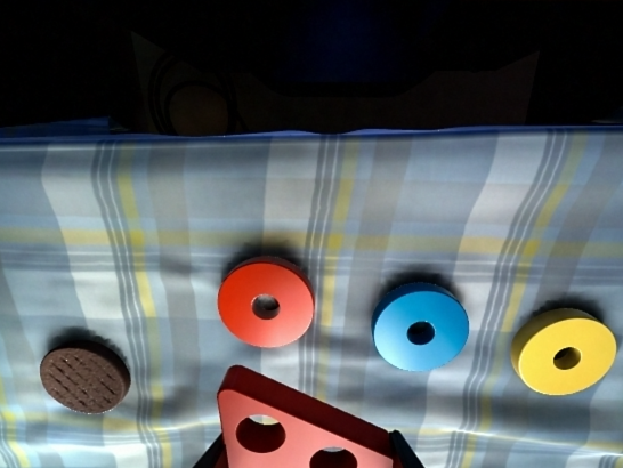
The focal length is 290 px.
| the red disc at <250, 325> to the red triangle at <261, 454> dist (m) | 0.064 |
| farther one between the red triangle at <261, 454> and the red disc at <250, 325> | red disc |
| farther from lens, the blue disc at <419, 296> or the spot at <527, 438> | spot at <527, 438> |
| depth to the yellow disc at <588, 355> (m) | 0.130 |
| the spot at <454, 374> depth estimate (m) | 0.147 |
| 3D distance between the dark brown cookie at <77, 373> and the yellow disc at <588, 355> (m) | 0.254 |
